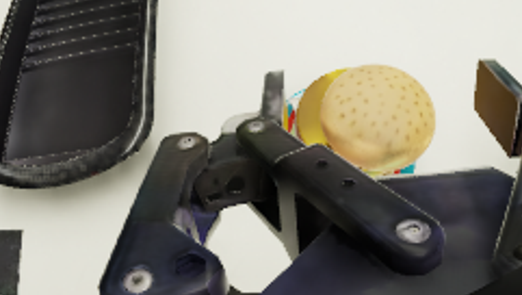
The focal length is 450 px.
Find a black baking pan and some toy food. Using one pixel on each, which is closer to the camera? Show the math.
Black baking pan: at (72, 105), depth ≈ 32.5 cm
Toy food: at (399, 133), depth ≈ 22.7 cm
Comparison: 22.7 < 32.5
Answer: toy food
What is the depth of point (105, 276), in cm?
7.3
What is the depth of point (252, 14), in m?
0.37
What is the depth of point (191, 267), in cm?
8.0
